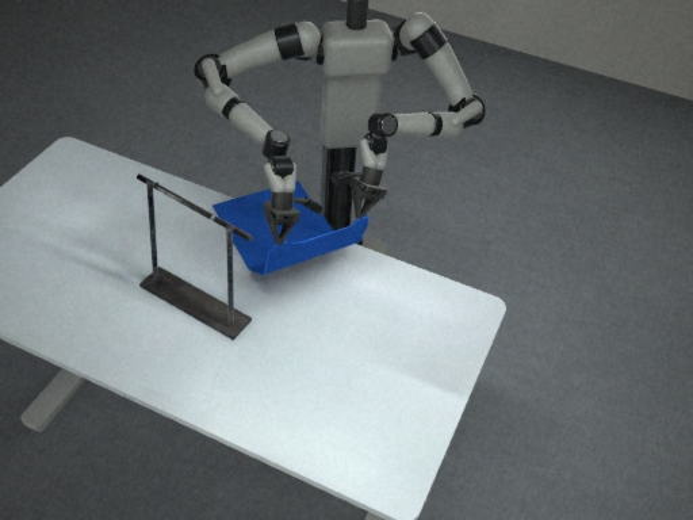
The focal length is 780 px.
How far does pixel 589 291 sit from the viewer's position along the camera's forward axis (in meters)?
3.34

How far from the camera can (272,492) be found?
8.673 feet

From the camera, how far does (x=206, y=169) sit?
147.23 inches

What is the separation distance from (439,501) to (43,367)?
5.058 feet

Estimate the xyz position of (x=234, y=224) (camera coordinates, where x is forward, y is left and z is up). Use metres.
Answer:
(2.410, 0.346, 0.111)

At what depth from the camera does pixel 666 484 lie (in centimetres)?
274.5

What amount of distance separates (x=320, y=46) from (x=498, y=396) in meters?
1.51

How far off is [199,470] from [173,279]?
2.642 feet

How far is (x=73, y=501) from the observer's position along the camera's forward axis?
8.472 ft

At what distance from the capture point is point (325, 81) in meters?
2.27

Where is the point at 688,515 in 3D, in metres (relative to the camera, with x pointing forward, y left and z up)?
(2.670, -1.174, -0.877)

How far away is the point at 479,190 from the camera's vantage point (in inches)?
147.60

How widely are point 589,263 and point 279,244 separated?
1.91 metres

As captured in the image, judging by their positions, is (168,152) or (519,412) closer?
(519,412)

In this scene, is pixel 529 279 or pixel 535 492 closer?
pixel 535 492

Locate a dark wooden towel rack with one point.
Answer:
(199, 302)

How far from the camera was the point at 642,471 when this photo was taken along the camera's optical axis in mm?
2773

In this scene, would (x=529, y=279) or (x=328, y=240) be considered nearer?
(x=328, y=240)
